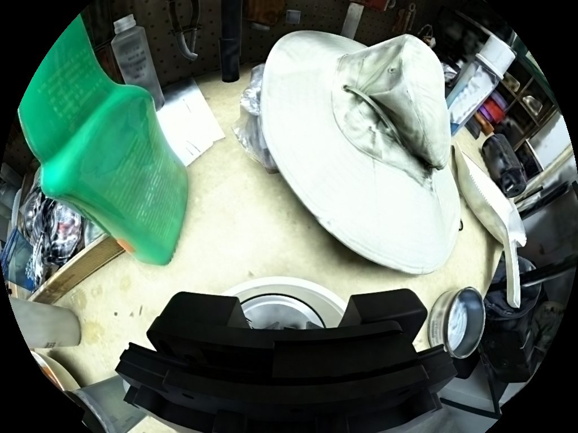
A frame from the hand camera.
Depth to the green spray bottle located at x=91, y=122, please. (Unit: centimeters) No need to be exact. 6 cm from the camera.
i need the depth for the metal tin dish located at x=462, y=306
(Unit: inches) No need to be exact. The camera is 7 in from the metal tin dish located at x=462, y=306.
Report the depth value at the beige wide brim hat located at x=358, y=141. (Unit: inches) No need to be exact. Depth: 7 in.
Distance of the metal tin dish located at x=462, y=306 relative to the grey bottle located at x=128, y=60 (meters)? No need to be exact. Straight line: 0.55 m.
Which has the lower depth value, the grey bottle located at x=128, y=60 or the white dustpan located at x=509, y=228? Closer: the grey bottle
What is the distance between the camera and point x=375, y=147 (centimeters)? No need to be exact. I'd estimate 18 cm.
